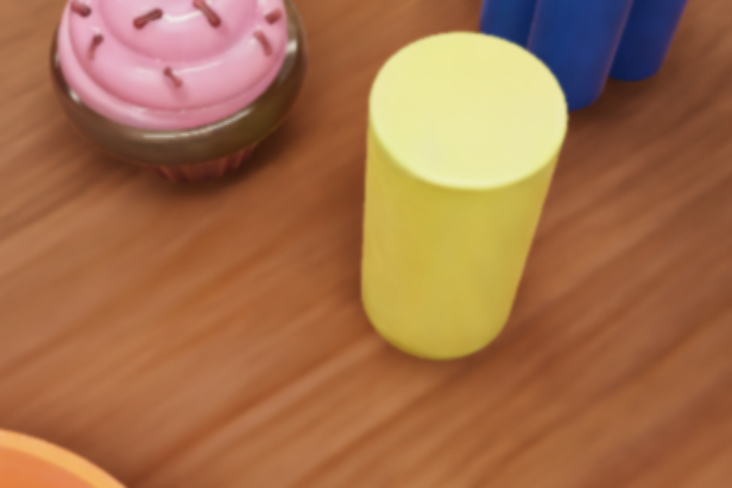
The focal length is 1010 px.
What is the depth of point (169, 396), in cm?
18.9
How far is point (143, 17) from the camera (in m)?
0.177
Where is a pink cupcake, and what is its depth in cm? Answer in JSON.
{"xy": [171, 21], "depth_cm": 17.8}
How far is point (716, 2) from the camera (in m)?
0.246
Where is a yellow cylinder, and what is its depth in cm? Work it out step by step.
Pixel: (479, 145)
Opposite edges: (365, 192), (544, 200)
Size in the image = sqrt((544 - 365)^2 + (200 - 192)^2) = 179 px
True size ≈ 2.8 cm
Depth = focal length * true size / size in the image = 1010 * 2.8 / 179 = 15.8 cm
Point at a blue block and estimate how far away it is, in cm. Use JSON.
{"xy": [595, 4], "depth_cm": 19.9}
